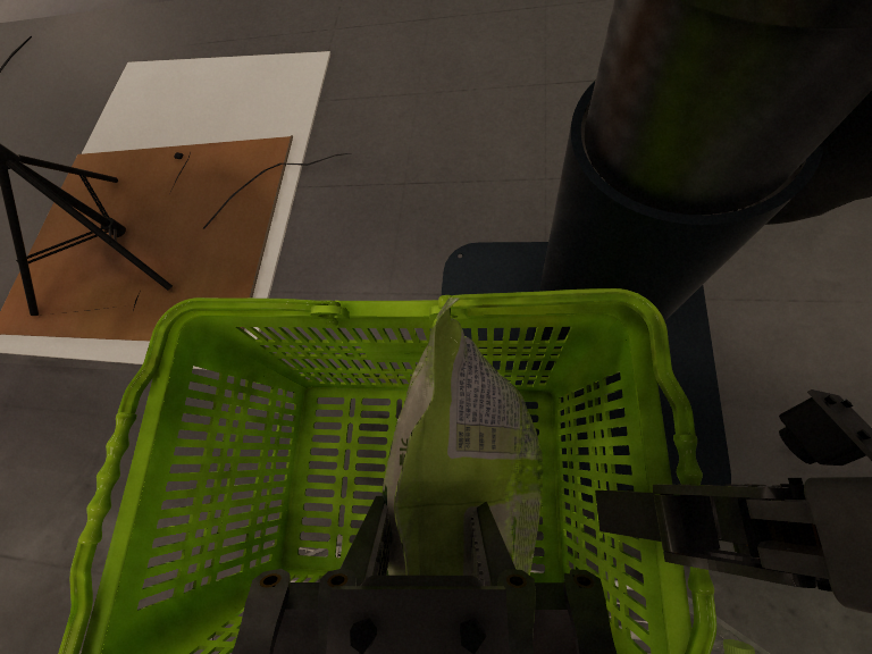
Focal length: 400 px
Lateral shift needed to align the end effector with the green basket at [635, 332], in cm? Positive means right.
+13.1

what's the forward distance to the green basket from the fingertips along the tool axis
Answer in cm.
8.2

